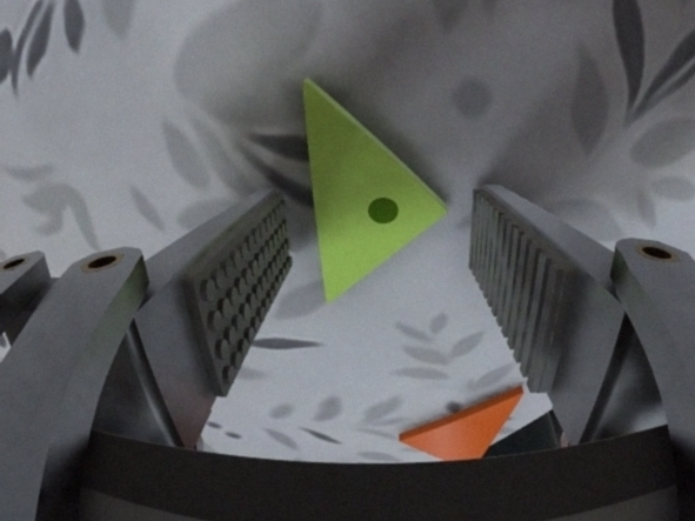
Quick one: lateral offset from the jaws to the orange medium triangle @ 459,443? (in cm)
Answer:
Right 4.2 centimeters.
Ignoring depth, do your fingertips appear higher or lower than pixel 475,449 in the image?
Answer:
Higher.
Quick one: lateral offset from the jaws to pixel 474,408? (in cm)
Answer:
Right 4.4 centimeters.
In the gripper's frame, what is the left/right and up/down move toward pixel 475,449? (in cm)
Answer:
Right 5.3 centimeters, down 13.8 centimeters.
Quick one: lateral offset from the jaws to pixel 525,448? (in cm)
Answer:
Right 16.5 centimeters.
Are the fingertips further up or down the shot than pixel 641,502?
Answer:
Up.
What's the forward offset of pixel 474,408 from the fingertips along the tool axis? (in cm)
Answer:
Approx. 3.0 centimeters.
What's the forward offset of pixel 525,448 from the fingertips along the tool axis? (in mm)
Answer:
Approx. 178 millimeters.
